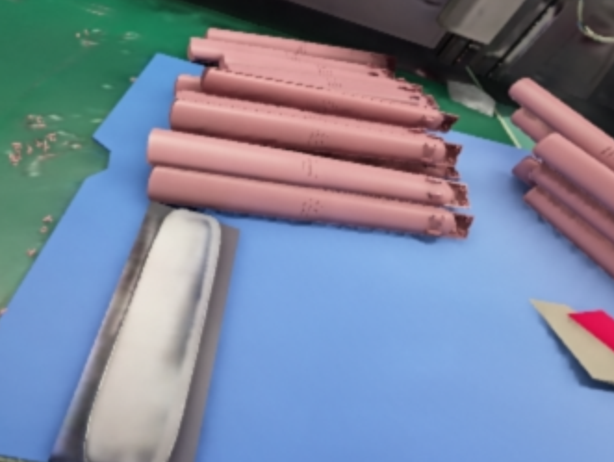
What is the depth value of the point at 514,329?
Approx. 34.8 centimetres

What's the camera's distance to the long pink tube at 282,171?
Approx. 28.5 centimetres

I want to know how far the point at 355,195 is from the camera.
Approx. 32.2 centimetres

Which one is less deep in the scene, the whitish elongated block at 143,372 or the point at 485,275?
The whitish elongated block at 143,372

Find the distance between the blue mat at 321,327 and the camera.
Approx. 27.0 centimetres

Which has the lower depth value, the point at 551,409 or the point at 173,153?
The point at 173,153

